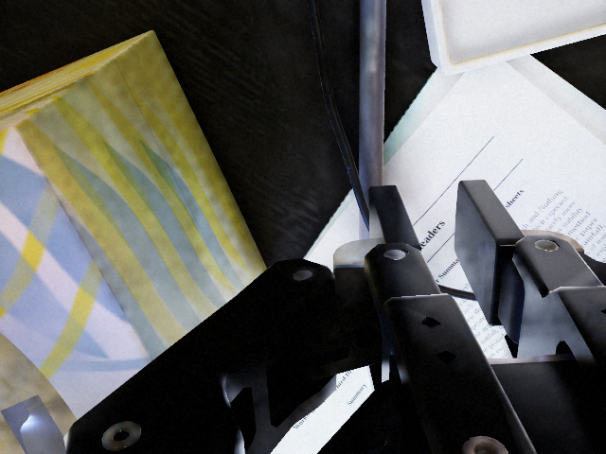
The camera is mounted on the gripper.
### distance camera the spot at 223,109
Round it.
It's about 0.24m away.

### Please compare the black cable at 319,33 and the spot at 578,275 and say which is nearer to the camera.
I'd say the spot at 578,275.

### What's the camera depth reading for the spot at 494,26? Round it.
Roughly 0.22m from the viewpoint.

